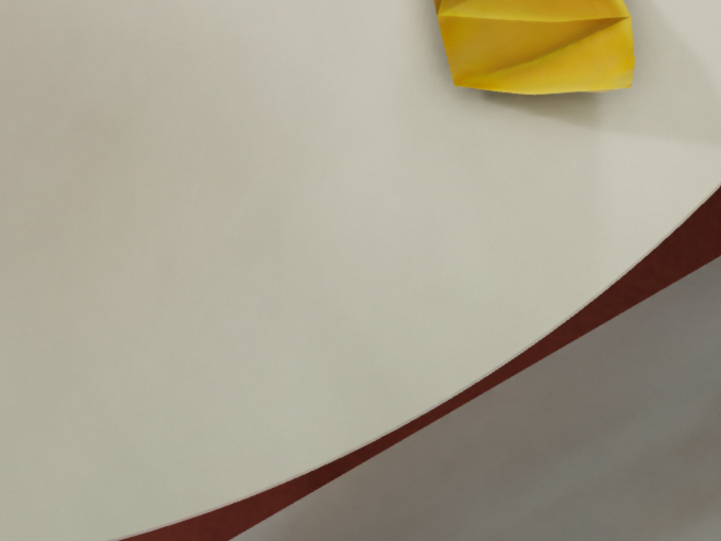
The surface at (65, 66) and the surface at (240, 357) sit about 10 centimeters from each other.
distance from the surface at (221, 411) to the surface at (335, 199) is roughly 7 centimeters
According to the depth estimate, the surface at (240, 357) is 39 centimeters from the camera.
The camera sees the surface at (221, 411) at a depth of 39 centimeters.
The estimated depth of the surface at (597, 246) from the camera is 39 centimeters.
